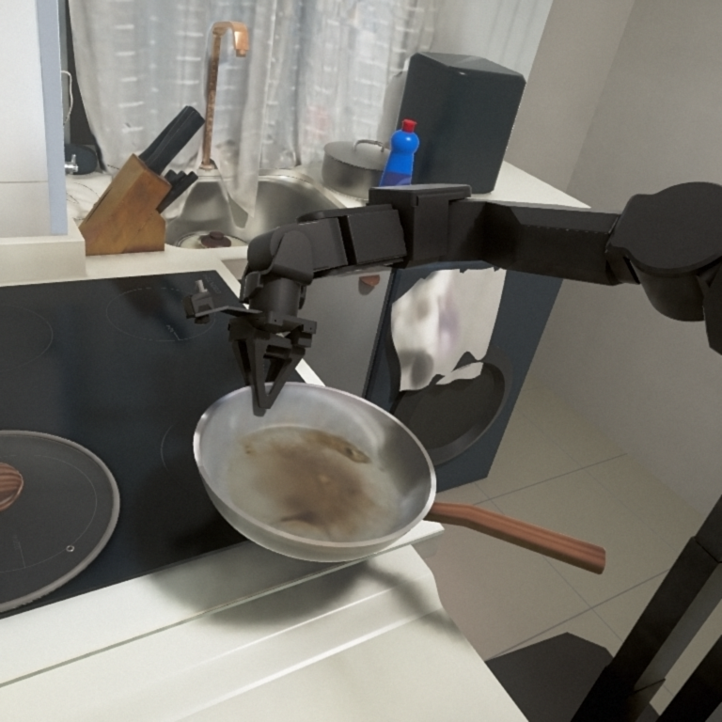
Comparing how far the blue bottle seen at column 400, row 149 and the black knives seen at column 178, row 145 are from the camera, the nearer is the black knives.
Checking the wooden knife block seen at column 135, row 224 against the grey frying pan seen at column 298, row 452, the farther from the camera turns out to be the wooden knife block.
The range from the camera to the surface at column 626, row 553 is 2.1 m.
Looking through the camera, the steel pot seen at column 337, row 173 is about 1.7 m away.
